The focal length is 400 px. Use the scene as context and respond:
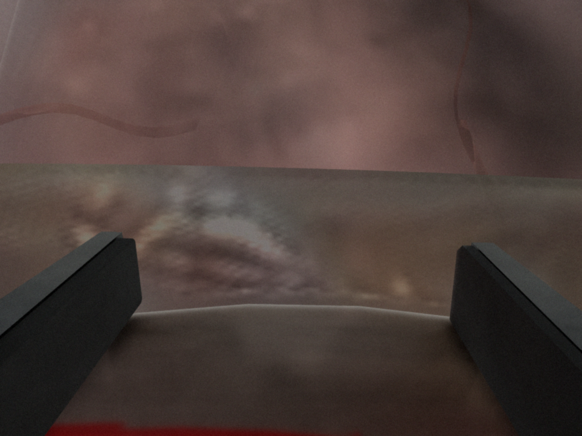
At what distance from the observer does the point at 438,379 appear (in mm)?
71

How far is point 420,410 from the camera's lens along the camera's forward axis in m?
0.068

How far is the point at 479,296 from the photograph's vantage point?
6.6 cm

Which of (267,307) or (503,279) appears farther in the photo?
(267,307)

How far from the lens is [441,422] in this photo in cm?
6.8

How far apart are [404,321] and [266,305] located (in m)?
0.028

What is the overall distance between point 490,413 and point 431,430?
1.1 cm

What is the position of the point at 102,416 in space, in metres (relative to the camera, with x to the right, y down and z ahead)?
(-0.032, 0.034, 0.069)

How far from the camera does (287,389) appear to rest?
2.74 inches

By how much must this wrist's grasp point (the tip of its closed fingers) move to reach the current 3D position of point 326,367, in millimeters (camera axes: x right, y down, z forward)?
(6, 16, -7)

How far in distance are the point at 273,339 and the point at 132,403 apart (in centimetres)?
2.7

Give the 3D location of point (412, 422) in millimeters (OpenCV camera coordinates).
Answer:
(20, 34, 68)

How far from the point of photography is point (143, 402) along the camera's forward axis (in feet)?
0.228

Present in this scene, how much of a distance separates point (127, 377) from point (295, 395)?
0.099 ft

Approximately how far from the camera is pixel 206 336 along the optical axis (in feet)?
0.248

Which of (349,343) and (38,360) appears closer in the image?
(38,360)

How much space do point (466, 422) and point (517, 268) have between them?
27mm

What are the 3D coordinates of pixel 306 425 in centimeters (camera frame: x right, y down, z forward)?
(0.3, 3.5, 6.7)

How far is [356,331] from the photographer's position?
0.248ft

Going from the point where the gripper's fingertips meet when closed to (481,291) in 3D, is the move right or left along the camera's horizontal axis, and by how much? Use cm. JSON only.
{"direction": "right", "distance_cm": 3.1}

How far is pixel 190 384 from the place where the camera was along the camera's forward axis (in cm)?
7.1

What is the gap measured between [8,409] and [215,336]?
35mm

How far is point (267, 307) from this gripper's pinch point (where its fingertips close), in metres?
0.010

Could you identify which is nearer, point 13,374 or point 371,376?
point 13,374
